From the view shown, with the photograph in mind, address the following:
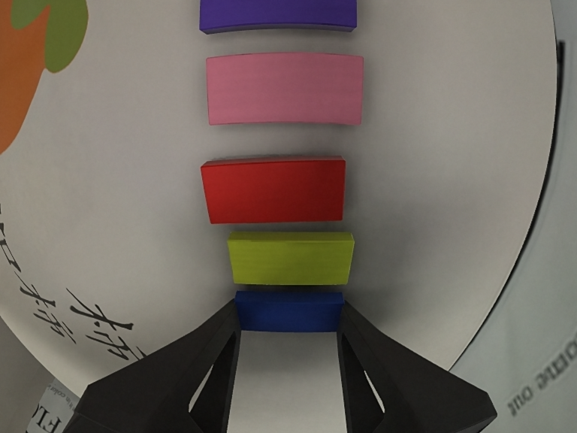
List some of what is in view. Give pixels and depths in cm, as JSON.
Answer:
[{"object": "pink domino", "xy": [312, 100], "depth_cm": 6.4}, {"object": "blue domino", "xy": [320, 308], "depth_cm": 9.6}, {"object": "red domino", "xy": [254, 196], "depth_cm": 7.7}, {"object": "yellow domino", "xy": [330, 264], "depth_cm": 8.9}]

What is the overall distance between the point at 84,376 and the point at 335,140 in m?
0.392

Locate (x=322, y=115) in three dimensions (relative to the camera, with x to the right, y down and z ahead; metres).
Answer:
(0.010, -0.028, 0.066)

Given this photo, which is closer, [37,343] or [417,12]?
[417,12]

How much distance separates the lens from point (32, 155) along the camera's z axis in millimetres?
75

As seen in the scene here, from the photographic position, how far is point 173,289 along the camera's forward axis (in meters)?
0.108

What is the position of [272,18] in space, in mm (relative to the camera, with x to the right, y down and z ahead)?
(-4, -54, 53)

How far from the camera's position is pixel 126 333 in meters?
0.131

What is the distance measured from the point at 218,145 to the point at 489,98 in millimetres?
101

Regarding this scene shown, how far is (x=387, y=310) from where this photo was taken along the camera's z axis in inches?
4.39

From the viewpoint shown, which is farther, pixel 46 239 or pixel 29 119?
pixel 46 239

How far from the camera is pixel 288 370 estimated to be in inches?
5.50

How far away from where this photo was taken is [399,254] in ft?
0.314

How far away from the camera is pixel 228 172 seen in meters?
0.074

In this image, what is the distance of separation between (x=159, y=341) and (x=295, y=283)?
0.108 m

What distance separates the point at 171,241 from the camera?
0.095 meters

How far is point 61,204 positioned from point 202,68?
0.097 metres

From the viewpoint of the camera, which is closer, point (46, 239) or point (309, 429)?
point (46, 239)
